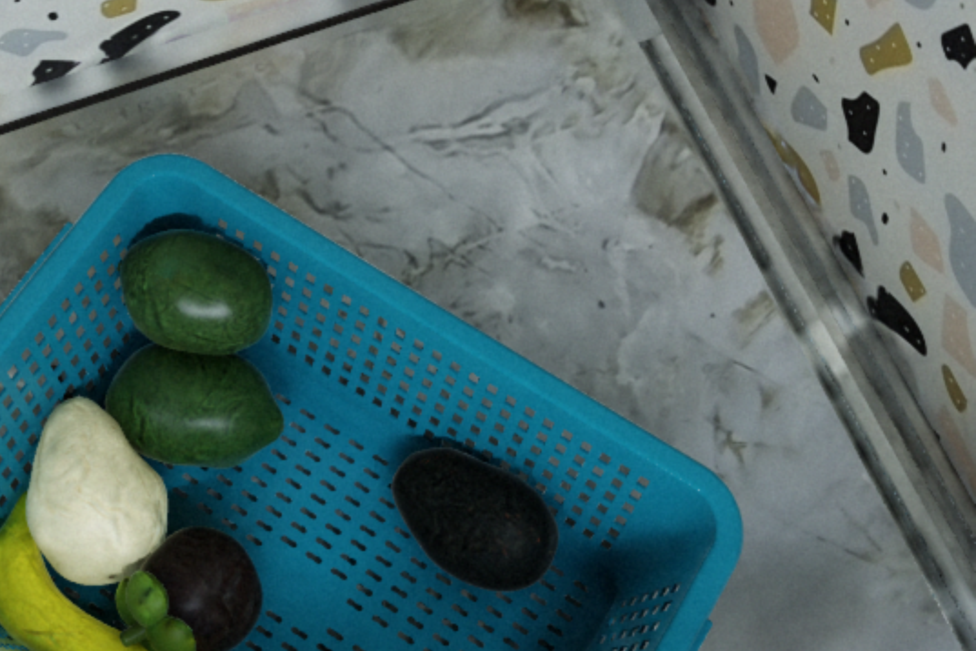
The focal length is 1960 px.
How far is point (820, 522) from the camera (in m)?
1.023
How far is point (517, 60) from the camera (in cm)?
113.6
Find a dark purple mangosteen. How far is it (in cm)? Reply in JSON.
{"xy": [199, 595], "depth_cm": 92.6}
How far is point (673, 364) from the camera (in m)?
1.057
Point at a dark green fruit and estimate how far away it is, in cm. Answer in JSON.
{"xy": [222, 402], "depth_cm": 96.3}
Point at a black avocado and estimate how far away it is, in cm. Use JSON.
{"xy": [486, 526], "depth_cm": 95.3}
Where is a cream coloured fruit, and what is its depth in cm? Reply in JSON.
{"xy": [80, 491], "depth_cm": 93.8}
